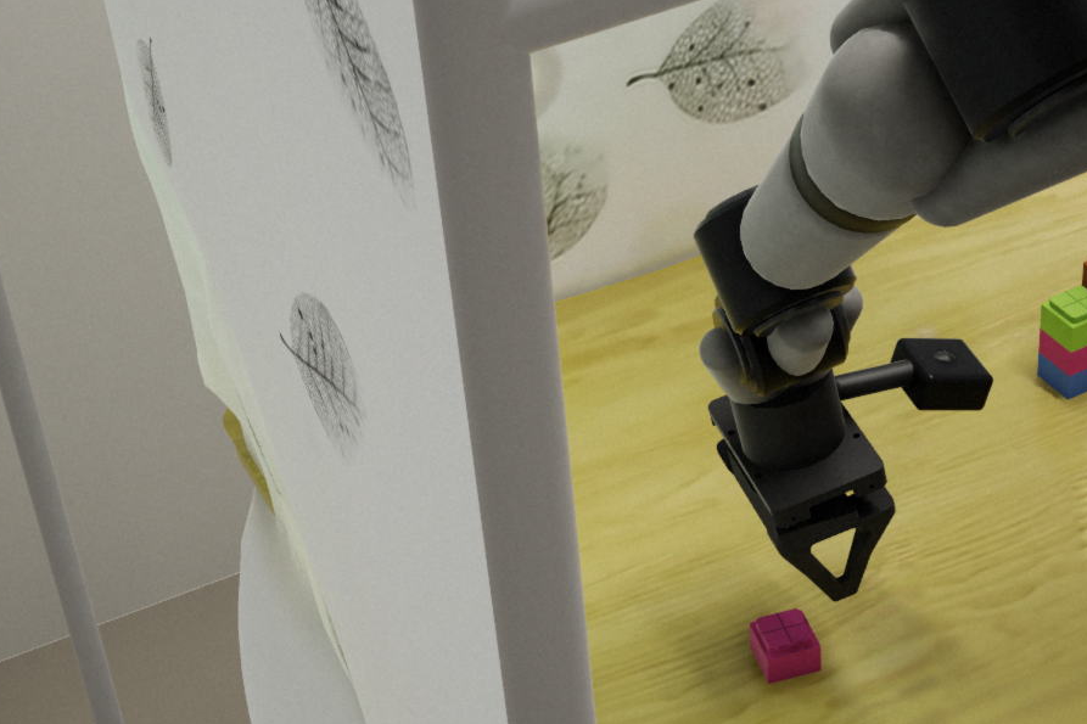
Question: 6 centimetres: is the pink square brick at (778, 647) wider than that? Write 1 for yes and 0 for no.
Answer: 0

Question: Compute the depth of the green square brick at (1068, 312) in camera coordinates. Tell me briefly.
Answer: It's roughly 146 centimetres from the lens.

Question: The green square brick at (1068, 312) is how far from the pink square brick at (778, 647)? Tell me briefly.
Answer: I'd say 32 centimetres.

